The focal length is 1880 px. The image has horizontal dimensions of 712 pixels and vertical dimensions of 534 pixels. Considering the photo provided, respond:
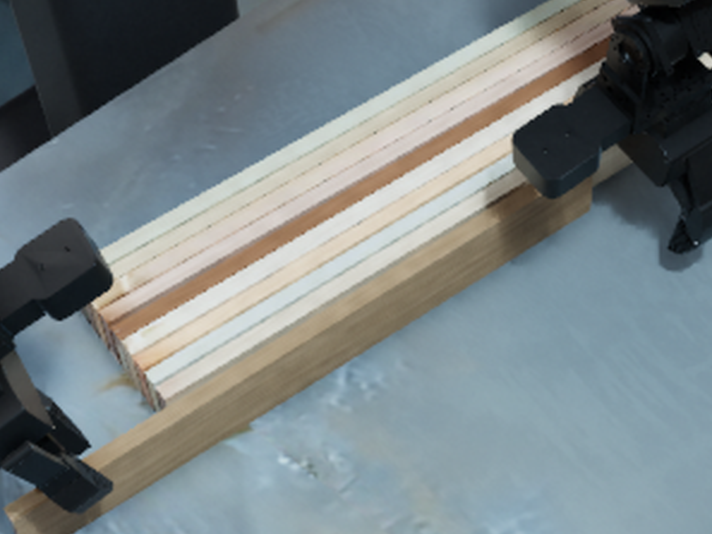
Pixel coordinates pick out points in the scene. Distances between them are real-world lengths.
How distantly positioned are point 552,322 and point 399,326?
117 millimetres

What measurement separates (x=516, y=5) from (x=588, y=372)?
372 mm

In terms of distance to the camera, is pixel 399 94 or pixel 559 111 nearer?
pixel 559 111

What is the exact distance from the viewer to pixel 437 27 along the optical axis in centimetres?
163.2

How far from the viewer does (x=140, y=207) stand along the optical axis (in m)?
1.54

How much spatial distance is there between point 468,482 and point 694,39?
36.1 centimetres

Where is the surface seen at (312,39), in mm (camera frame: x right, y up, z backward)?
(-37, 197, -1634)

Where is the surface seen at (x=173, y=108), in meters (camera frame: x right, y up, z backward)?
(-0.155, 0.135, -1.600)

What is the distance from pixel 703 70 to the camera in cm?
132.9

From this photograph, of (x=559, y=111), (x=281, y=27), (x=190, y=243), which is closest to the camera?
(x=559, y=111)

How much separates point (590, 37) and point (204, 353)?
0.42 metres

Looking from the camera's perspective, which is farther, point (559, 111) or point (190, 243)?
point (190, 243)

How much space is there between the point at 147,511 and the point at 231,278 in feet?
0.61

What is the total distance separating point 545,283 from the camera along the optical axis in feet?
4.84

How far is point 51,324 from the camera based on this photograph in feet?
4.86

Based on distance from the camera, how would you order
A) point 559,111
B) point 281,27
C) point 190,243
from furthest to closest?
1. point 281,27
2. point 190,243
3. point 559,111

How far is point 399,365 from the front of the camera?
1442 mm

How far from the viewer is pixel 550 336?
1.45m

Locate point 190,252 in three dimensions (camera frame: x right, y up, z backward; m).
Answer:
(-0.127, 0.011, -1.437)

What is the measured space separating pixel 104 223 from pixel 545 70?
1.236 feet

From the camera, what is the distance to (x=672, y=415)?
1.40 metres

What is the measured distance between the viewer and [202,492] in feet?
4.56
